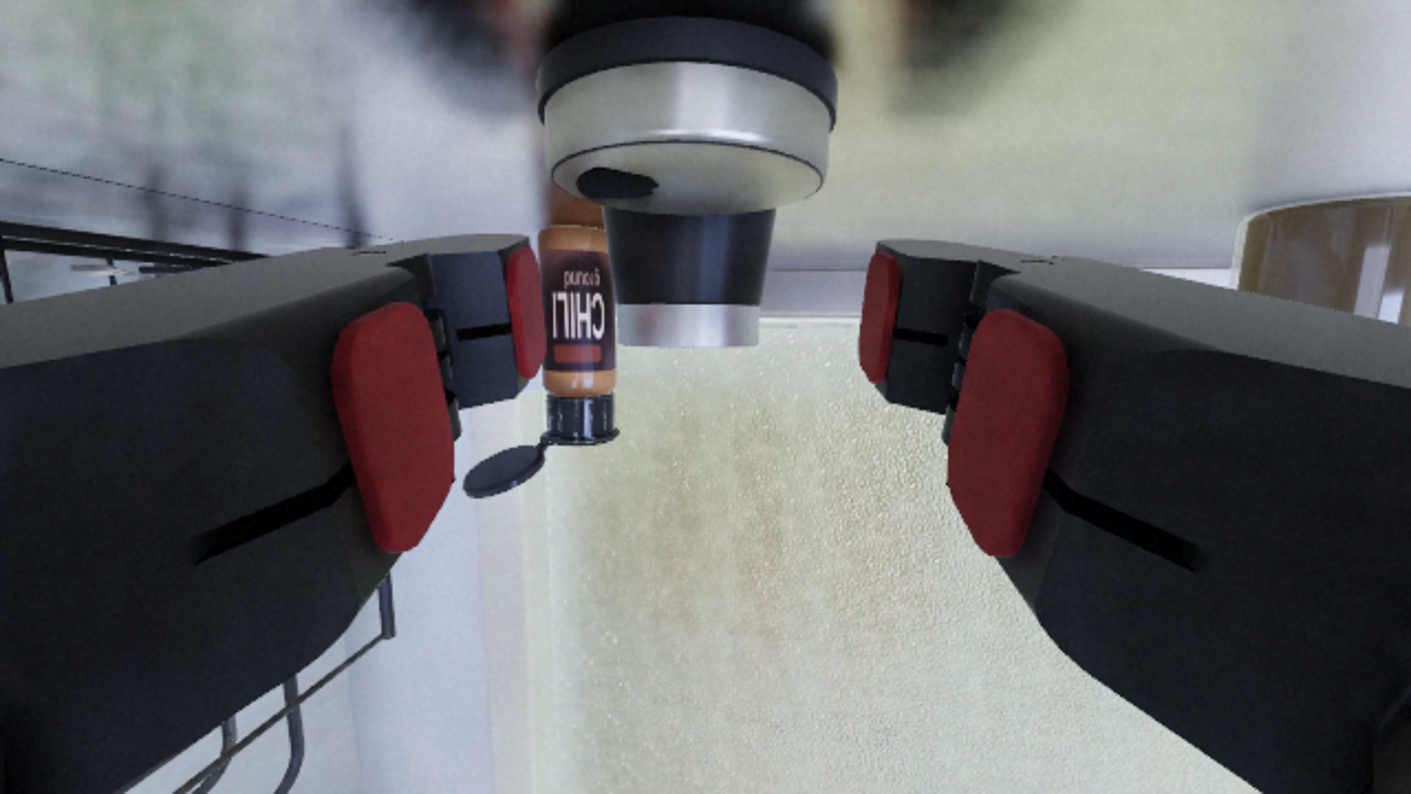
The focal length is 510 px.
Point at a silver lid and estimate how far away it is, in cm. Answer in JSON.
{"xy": [631, 129], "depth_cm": 7.9}
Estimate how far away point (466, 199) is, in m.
0.197
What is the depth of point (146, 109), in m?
0.113
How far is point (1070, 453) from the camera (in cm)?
6.1
